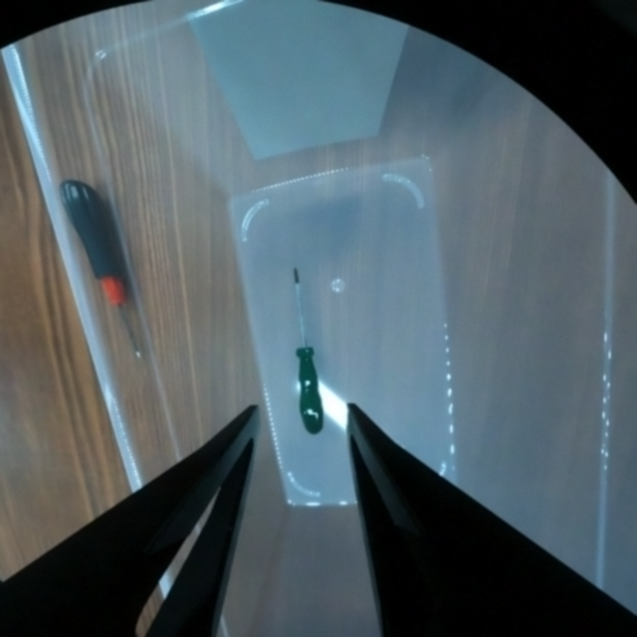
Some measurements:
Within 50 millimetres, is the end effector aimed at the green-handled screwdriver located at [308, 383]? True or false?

True.

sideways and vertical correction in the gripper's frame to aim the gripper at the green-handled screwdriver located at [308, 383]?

0.2 centimetres to the right and 1.9 centimetres down.

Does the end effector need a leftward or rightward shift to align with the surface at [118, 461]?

Left.

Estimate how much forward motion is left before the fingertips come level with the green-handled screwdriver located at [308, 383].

5.0 centimetres.

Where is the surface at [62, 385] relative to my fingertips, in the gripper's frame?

24.5 centimetres to the left, 4.7 centimetres down and 9.8 centimetres forward.

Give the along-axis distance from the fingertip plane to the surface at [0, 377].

10.8 centimetres.

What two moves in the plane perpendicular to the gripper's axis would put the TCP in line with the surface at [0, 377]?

31.4 centimetres to the left and 4.2 centimetres down.

